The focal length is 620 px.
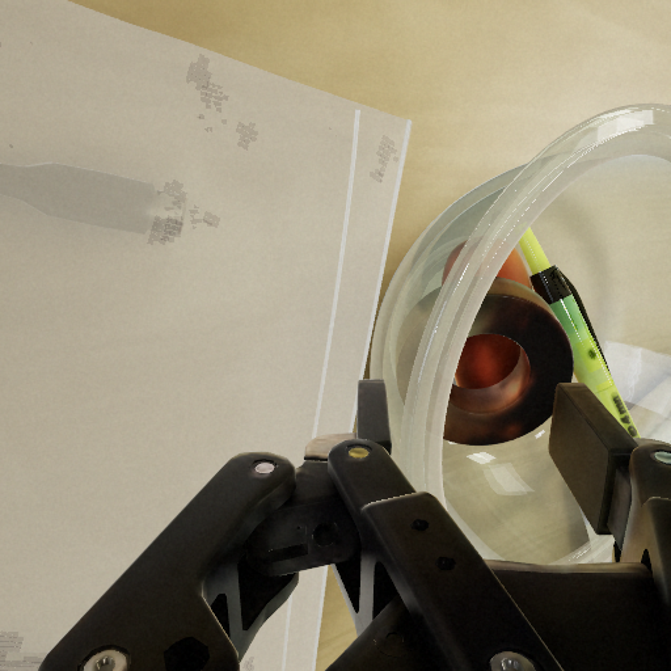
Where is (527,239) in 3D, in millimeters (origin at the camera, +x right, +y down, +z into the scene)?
(78, -39, 250)

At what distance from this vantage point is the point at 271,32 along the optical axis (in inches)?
7.39

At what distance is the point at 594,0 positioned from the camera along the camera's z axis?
261 millimetres

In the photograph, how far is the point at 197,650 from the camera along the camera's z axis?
7.9cm

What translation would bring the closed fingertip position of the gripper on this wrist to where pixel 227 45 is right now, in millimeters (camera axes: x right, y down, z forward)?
(-68, -106, 11)

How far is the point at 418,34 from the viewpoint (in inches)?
8.55

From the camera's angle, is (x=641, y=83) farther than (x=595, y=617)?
Yes

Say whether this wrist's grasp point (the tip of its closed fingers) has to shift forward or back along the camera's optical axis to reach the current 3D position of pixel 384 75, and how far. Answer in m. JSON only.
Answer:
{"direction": "forward", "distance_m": 0.044}

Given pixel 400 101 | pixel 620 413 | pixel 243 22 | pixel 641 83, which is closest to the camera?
pixel 243 22

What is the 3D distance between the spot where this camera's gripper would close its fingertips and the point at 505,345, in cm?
8.7

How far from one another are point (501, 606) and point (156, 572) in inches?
1.91

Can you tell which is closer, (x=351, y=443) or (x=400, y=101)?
(x=351, y=443)

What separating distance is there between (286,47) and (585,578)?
169mm

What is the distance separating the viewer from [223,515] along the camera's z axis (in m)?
0.10

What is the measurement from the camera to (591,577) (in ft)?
0.30

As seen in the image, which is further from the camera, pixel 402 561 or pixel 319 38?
pixel 319 38

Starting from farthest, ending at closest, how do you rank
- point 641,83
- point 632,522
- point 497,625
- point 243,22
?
point 641,83 → point 243,22 → point 632,522 → point 497,625

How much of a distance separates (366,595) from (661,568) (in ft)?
0.15

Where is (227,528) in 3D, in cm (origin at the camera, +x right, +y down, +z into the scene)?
(-1.7, 3.1, 9.9)

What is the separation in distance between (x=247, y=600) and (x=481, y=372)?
16.0 cm

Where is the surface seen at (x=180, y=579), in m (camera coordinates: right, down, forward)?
(-0.022, 0.035, 0.088)

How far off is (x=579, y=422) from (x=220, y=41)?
14.5 cm

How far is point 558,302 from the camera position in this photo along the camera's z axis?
0.25m

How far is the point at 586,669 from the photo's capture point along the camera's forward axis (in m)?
0.08

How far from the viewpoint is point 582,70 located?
26.9 cm

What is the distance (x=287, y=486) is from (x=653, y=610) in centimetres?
6.1

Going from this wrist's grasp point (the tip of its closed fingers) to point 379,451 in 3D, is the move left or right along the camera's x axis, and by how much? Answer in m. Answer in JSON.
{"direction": "left", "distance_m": 0.028}
